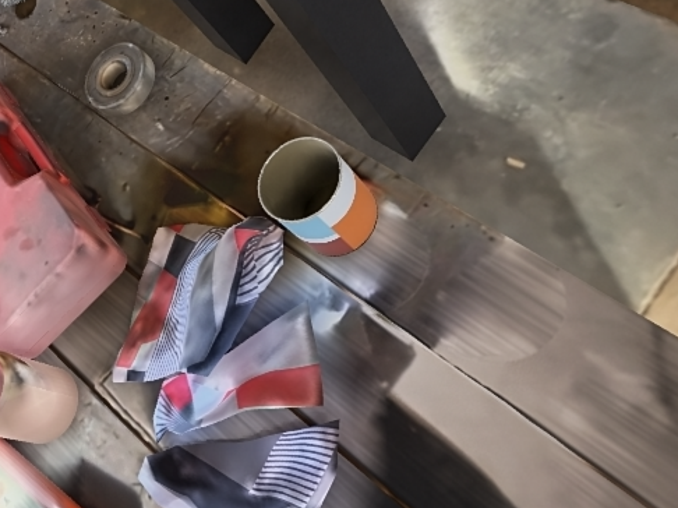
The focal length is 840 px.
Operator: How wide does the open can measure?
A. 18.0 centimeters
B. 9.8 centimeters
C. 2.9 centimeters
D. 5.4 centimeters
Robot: B.
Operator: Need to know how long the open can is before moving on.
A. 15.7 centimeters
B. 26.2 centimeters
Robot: A.
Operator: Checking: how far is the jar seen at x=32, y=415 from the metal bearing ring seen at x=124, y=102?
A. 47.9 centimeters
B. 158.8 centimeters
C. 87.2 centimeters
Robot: A.
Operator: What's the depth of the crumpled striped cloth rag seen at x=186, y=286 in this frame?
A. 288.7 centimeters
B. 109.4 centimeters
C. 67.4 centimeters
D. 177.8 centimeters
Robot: B.
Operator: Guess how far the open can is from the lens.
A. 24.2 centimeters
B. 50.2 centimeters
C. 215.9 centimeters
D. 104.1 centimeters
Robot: D.
